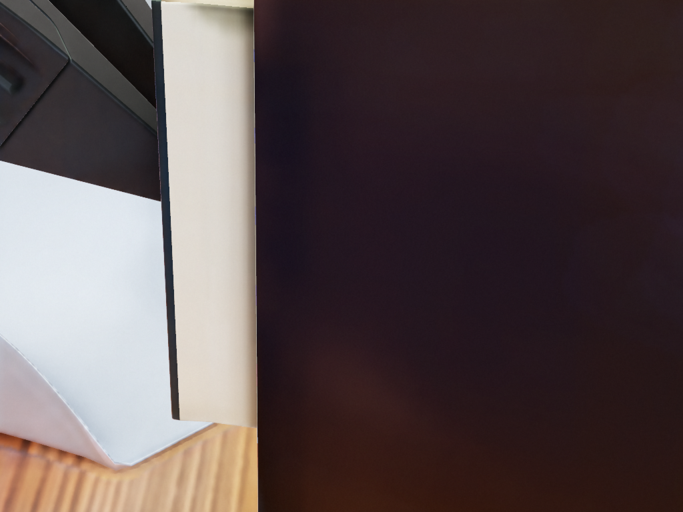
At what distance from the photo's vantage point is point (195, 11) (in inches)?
9.08

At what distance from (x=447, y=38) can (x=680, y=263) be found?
5.3 centimetres

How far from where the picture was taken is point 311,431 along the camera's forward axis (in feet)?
0.86

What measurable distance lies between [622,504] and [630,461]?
0.033 feet

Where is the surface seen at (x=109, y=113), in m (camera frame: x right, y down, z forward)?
(-0.044, -0.027, 0.275)

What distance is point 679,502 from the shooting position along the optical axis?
255 millimetres

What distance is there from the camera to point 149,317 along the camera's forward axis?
0.49 metres

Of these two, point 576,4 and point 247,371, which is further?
point 247,371

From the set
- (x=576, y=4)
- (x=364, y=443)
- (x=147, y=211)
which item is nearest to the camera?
(x=576, y=4)

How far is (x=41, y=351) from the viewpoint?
47.1 cm

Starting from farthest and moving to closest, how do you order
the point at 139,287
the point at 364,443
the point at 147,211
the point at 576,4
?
1. the point at 147,211
2. the point at 139,287
3. the point at 364,443
4. the point at 576,4

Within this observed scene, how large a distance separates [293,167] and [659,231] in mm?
59

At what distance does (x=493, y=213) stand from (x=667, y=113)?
3.2cm

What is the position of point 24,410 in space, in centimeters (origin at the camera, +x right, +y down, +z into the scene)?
(-9.5, 4.6, 43.2)

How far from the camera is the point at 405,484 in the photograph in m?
0.26

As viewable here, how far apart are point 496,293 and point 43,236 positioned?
12.68 inches

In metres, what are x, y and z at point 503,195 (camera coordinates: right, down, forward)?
(0.026, -0.010, 0.229)

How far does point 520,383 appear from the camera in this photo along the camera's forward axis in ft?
0.81

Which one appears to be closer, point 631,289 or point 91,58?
point 631,289

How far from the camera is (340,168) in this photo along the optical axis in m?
0.23

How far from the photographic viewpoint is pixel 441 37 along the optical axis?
0.22 meters

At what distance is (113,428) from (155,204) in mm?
134

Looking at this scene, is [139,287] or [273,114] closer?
[273,114]
